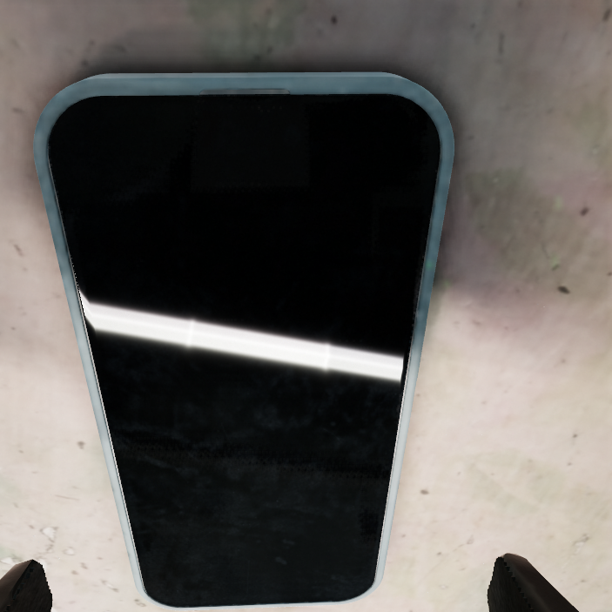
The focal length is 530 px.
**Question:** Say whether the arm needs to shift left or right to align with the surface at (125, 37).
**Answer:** left

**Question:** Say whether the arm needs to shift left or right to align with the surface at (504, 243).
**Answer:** right

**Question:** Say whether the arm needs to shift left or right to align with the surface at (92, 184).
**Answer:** left

